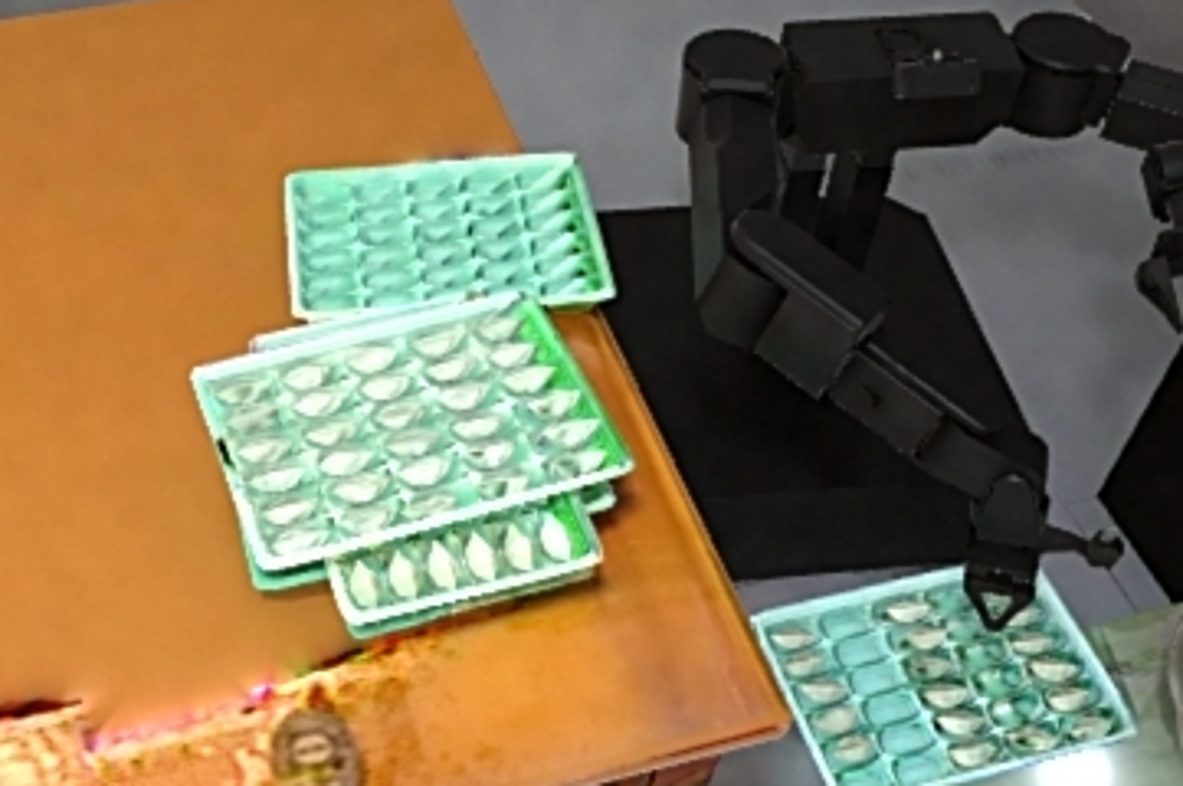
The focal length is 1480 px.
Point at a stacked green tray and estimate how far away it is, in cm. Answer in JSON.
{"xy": [424, 378], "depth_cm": 137.3}
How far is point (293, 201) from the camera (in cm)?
162.5
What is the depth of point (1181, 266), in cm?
155.1
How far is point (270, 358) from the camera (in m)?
1.361
